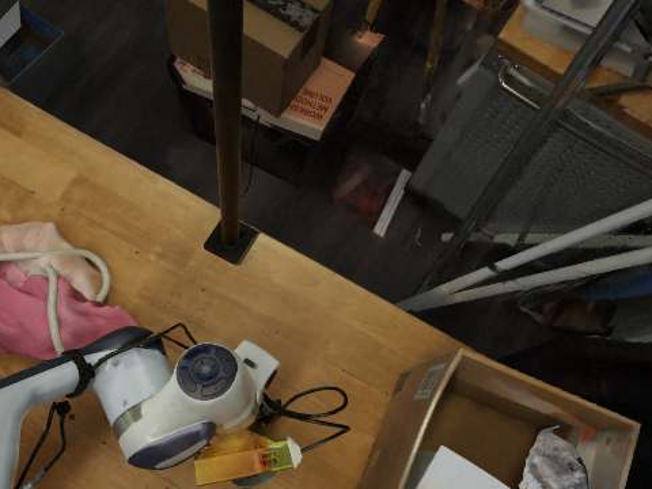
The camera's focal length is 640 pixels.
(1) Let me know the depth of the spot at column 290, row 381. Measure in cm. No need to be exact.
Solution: 112 centimetres.
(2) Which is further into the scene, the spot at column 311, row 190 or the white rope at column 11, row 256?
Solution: The spot at column 311, row 190.
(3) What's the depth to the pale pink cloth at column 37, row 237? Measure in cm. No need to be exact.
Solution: 108 centimetres.
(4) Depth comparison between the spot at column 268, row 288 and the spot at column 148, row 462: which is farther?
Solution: The spot at column 268, row 288.
